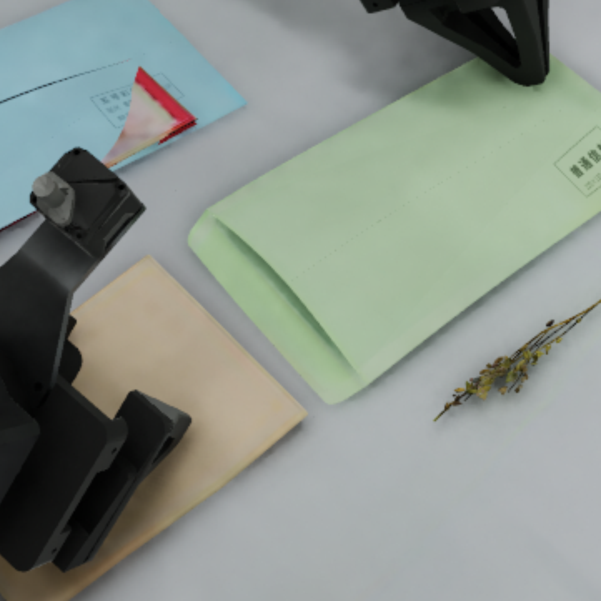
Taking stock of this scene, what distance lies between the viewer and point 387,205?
2.033 feet

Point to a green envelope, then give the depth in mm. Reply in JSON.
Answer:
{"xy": [318, 230], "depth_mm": 606}

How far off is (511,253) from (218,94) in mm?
168

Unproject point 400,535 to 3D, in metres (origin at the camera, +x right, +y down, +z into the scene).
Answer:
(0.040, 0.094, 0.544)

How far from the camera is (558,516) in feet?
1.82

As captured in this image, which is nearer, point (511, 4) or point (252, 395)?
point (252, 395)

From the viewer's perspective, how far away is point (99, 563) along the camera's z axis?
0.52 meters

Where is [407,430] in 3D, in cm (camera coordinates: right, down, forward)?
(4.5, 5.5, 57.1)

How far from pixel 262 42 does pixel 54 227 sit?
271mm

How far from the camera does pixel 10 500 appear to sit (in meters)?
0.47

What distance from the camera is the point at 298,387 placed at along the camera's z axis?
0.58 m

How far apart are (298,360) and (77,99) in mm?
175

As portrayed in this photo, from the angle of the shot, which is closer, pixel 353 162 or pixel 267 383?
pixel 267 383

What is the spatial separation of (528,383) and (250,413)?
0.411ft

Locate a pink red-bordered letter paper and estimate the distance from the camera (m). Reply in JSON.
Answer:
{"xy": [147, 114], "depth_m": 0.652}

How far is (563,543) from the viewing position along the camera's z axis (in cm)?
54.8

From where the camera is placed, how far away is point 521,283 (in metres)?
0.62

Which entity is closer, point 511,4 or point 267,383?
point 267,383

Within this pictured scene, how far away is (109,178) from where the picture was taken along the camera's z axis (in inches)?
17.12

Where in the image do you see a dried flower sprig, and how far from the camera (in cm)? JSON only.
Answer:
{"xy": [480, 388], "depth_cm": 57.4}
